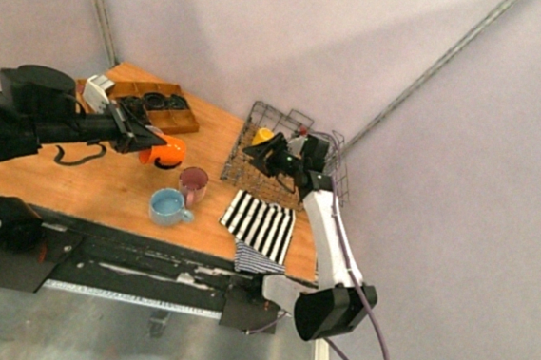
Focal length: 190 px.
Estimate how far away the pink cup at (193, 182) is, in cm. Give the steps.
Real size ≈ 12.9 cm
Edges: (193, 167), (193, 203)
Size in the image = 203 − 167 = 36 px
Distance from the camera = focal length × real size / size in the image = 190 × 12.9 / 36 = 68.1 cm
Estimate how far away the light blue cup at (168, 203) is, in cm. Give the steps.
Real size ≈ 11.9 cm
Edges: (166, 188), (173, 224)
Size in the image = √((173 − 166)² + (224 − 188)²) = 37 px
Distance from the camera = focal length × real size / size in the image = 190 × 11.9 / 37 = 61.1 cm
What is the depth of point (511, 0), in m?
0.543
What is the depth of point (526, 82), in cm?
45.6
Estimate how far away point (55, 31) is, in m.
0.634
